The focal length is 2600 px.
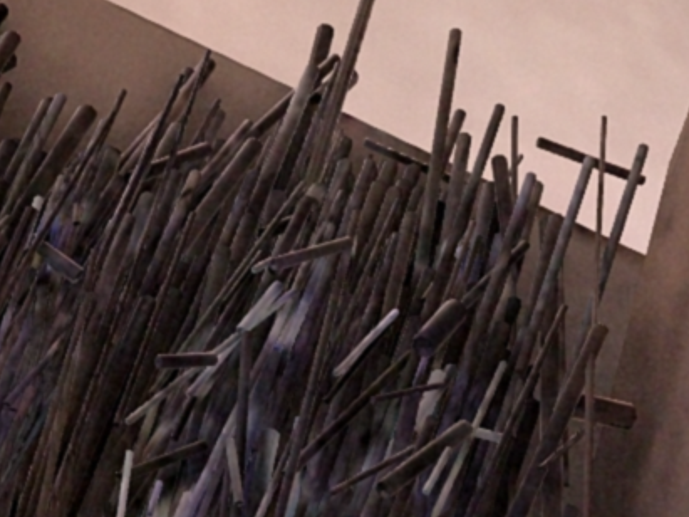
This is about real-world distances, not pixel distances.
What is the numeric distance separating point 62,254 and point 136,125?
0.211 ft

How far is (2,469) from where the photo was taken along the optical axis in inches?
16.13

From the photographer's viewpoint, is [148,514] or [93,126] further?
[93,126]

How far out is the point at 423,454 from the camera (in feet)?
1.389

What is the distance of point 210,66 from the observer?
1.710ft

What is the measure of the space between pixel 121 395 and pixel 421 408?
5.1cm

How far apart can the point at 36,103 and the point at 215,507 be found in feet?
0.377

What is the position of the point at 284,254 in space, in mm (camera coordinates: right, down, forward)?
(-10, -1, 447)

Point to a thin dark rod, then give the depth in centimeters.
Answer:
(527, 348), 46.0 centimeters

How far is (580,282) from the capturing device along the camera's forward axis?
53.7 cm

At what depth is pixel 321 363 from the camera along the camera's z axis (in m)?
0.434

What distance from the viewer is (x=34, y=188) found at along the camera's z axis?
0.463 meters

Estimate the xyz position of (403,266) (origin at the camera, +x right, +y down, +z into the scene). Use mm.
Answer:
(10, 1, 460)

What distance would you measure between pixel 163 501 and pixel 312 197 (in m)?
0.080

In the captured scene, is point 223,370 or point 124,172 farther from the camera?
point 124,172

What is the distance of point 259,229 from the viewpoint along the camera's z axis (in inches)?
18.49

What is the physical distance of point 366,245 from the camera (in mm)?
487

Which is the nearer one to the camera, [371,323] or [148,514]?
[148,514]
